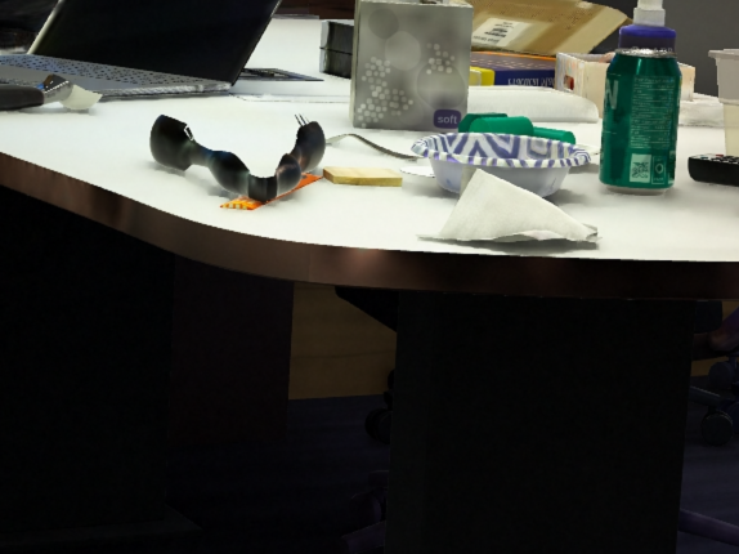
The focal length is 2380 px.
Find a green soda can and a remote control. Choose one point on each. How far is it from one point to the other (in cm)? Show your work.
Green soda can: pixel (631, 156), depth: about 204.3 cm
Remote control: pixel (711, 169), depth: about 215.2 cm
Gap in the image plane: about 8.2 cm
Depth gap = 215.2 - 204.3 = 10.9 cm
Straight-line distance = sqrt(gap in the image plane^2 + depth gap^2) = sqrt(8.2^2 + 10.9^2) = 13.6 cm
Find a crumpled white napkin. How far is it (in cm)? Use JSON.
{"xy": [514, 213], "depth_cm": 174.0}
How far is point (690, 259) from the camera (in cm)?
172.4
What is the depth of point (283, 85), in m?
2.874
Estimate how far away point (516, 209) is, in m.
1.740
